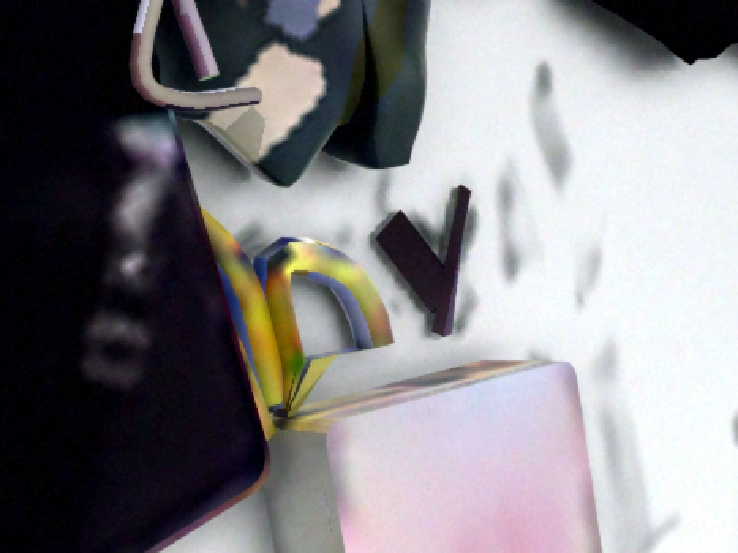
Operator: Next, the distance between the dark clip at x=427, y=283 and pixel x=402, y=237. I need it in centimeters.
Robot: 1.5
Operator: How far away does the dark clip at x=427, y=283 sit from the point where this was shot? I need it in centimeters.
Robot: 27.4
Operator: Find how much deeper pixel x=596, y=533 is than pixel x=294, y=457 in this image. I need it in centimeters.
Robot: 3.9
Operator: At what distance from the camera does pixel x=87, y=196 appear? I need it in centimeters.
Robot: 20.0
Operator: Which is the far one, pixel x=402, y=237 or pixel x=324, y=533?
Robot: pixel x=402, y=237
